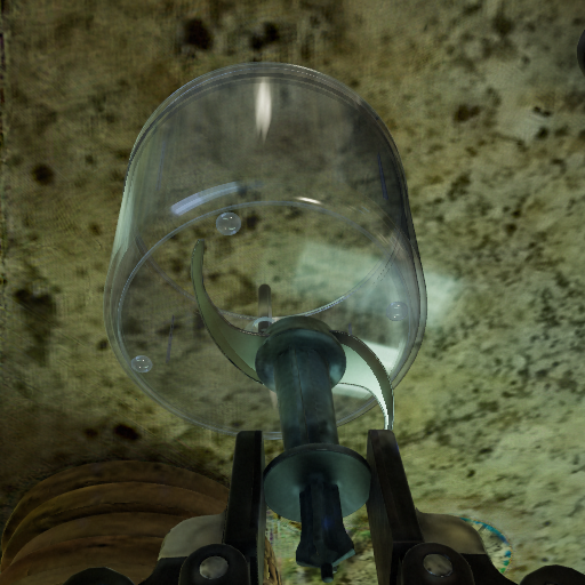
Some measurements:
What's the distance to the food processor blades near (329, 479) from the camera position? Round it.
About 5 inches.
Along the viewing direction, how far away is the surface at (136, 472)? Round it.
Close to 14 inches.
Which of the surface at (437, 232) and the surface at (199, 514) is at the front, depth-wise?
Going with the surface at (437, 232).
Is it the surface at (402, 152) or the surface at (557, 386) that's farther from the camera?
The surface at (557, 386) is more distant.
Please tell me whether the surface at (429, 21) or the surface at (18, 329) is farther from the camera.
I'd go with the surface at (18, 329).
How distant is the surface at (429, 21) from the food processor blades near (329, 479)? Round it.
Around 7 inches.
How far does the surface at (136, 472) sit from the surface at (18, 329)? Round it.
Around 5 inches, point to point.
